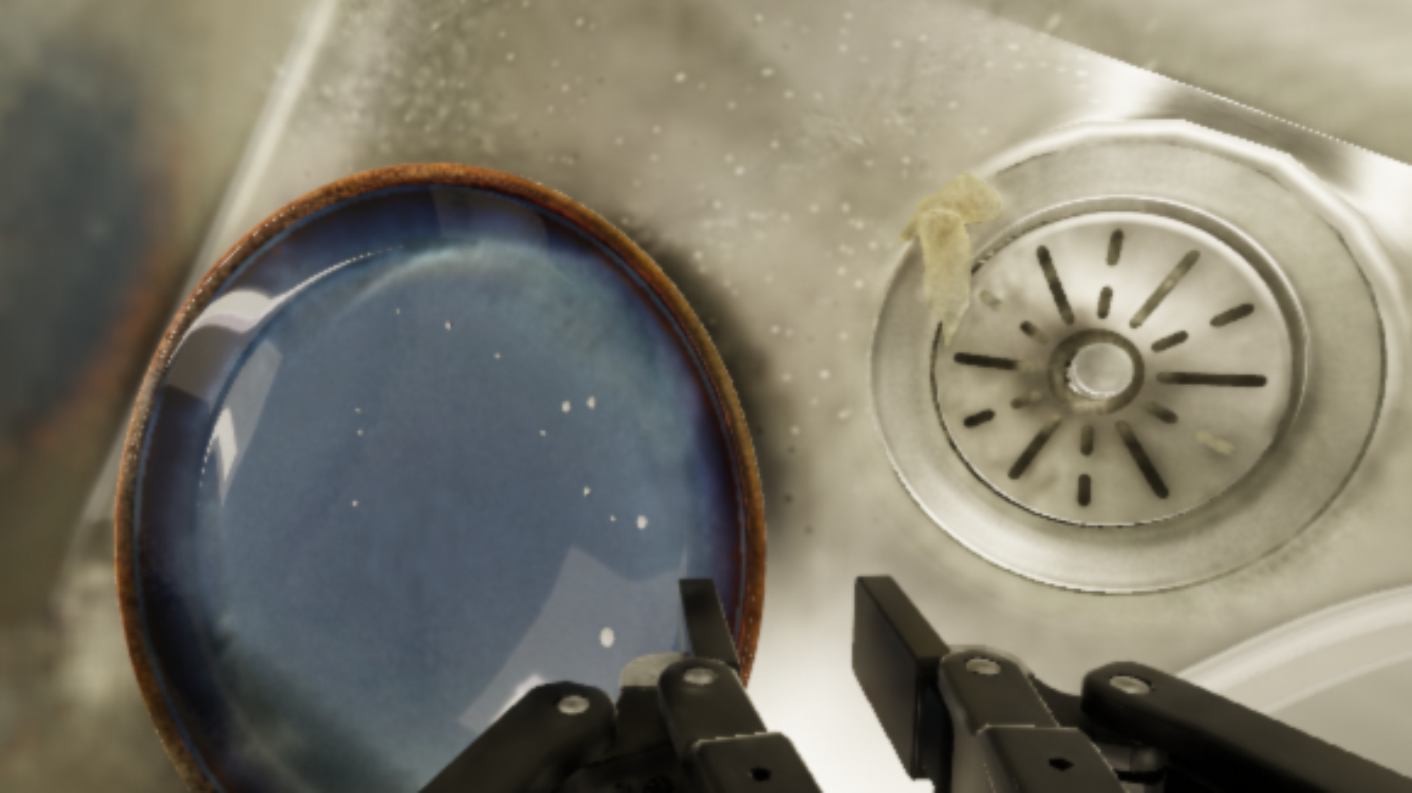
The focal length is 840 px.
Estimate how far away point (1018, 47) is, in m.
0.22
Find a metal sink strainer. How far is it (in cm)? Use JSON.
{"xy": [1096, 387], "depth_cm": 21.7}
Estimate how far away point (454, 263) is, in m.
0.26
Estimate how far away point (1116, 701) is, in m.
0.11
